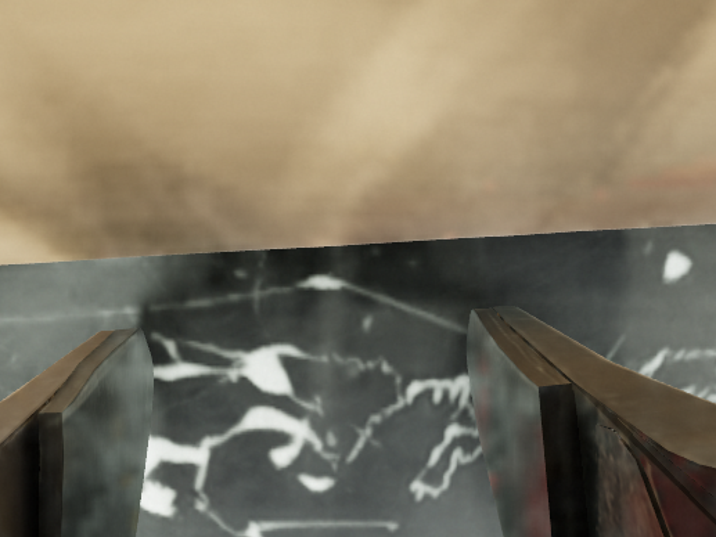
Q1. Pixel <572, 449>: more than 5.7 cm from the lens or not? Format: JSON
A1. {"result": true}

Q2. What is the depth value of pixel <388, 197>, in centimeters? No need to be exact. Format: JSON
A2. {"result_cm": 10}

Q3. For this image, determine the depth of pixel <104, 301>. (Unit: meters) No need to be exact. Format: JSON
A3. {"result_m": 0.16}

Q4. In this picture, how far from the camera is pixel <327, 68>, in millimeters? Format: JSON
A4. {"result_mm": 74}

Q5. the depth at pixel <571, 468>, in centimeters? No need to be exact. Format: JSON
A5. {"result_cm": 11}

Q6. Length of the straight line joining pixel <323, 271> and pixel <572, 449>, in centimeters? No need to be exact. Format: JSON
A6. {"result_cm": 6}

